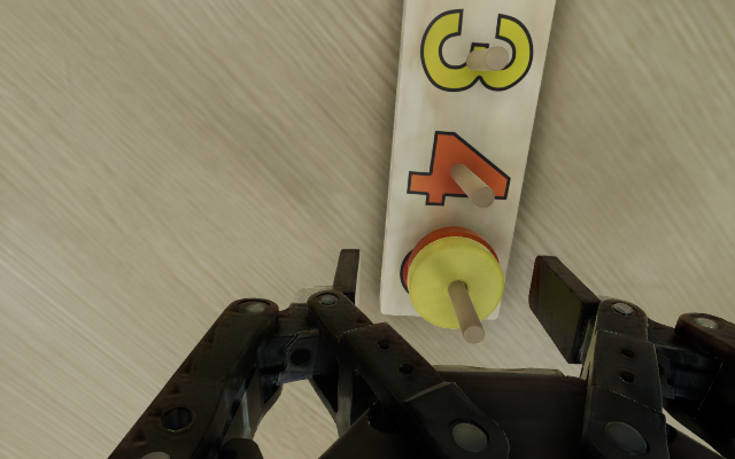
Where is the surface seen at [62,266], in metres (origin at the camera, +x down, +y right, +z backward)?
(0.017, -0.140, -0.199)

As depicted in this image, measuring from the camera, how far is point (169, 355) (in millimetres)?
215

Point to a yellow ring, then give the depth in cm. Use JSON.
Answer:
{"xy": [486, 278], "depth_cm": 16.5}

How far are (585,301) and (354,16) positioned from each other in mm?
130

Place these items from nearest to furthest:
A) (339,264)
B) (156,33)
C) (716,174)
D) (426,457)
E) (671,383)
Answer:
1. (426,457)
2. (671,383)
3. (339,264)
4. (156,33)
5. (716,174)

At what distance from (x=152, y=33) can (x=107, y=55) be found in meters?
0.02

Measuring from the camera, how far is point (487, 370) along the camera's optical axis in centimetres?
9.6

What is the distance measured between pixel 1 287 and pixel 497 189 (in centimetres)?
23.0

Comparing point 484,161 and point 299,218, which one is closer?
point 484,161

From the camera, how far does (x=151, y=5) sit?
0.540 feet

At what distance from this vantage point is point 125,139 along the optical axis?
0.18 m

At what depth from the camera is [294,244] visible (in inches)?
7.74

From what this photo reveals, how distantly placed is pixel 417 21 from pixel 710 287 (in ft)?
0.61

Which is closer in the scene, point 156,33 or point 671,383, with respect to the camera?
point 671,383

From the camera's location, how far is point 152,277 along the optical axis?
0.660 ft

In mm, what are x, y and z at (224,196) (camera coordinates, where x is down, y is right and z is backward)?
(-14, -63, -189)

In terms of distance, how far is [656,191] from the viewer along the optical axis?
190 millimetres

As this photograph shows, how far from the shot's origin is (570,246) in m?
0.20
